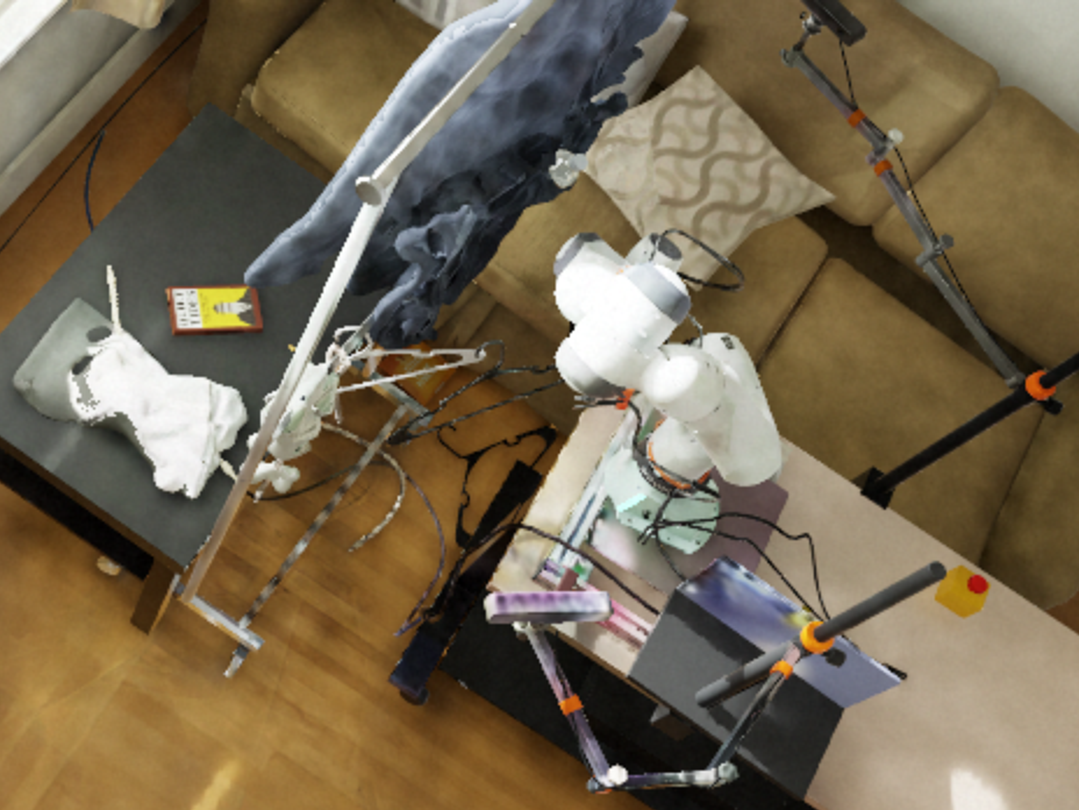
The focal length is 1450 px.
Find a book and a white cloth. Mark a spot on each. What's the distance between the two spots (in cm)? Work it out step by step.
Book: at (222, 308), depth ≈ 288.3 cm
White cloth: at (173, 427), depth ≈ 270.5 cm
Gap across the image ≈ 25.3 cm
Depth gap = 288.3 - 270.5 = 17.8 cm
Total distance = sqrt(gap across the image^2 + depth gap^2) = sqrt(25.3^2 + 17.8^2) = 30.9 cm
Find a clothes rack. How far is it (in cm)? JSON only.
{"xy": [391, 168], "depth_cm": 166.5}
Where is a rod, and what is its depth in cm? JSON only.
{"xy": [466, 352], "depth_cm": 261.0}
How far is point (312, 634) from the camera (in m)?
3.171
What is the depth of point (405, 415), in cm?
344.7
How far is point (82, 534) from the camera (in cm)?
289.1
